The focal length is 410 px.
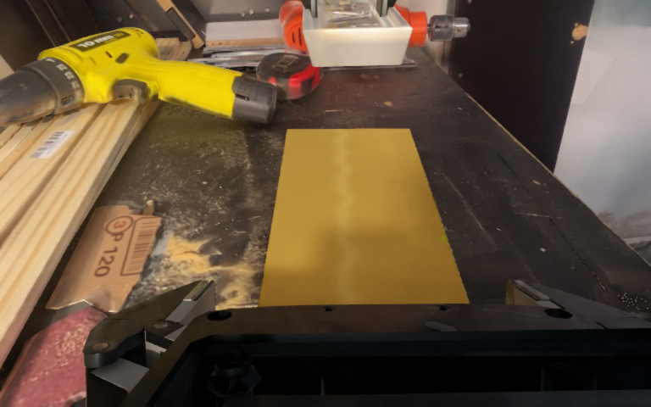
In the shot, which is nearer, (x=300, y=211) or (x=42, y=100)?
(x=300, y=211)

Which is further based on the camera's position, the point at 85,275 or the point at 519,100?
the point at 519,100

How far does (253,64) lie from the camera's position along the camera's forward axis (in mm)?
527

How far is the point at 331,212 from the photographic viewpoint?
208 mm

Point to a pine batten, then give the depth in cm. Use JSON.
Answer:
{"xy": [28, 269], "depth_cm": 21.4}

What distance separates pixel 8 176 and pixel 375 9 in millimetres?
316

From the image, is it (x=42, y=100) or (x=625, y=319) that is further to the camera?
(x=42, y=100)

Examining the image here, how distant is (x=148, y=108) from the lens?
1.337ft

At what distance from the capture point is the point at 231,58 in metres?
0.539

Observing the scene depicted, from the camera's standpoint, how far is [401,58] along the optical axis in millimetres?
310

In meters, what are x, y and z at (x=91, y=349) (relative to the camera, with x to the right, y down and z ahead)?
(-0.056, 0.035, 0.099)

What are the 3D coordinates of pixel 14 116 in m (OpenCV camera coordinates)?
(-0.228, -0.064, 0.304)

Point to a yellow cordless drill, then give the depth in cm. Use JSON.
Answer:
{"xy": [112, 55], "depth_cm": 36.9}

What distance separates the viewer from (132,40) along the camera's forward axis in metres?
0.393

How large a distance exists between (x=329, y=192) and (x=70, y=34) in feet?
1.766

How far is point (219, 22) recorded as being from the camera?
656mm

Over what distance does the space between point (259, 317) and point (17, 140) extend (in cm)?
33.1

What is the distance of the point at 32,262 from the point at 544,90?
0.841m

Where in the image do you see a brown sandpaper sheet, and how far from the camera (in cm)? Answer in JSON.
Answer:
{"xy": [105, 281], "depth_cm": 23.9}

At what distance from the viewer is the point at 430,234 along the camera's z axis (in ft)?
0.638
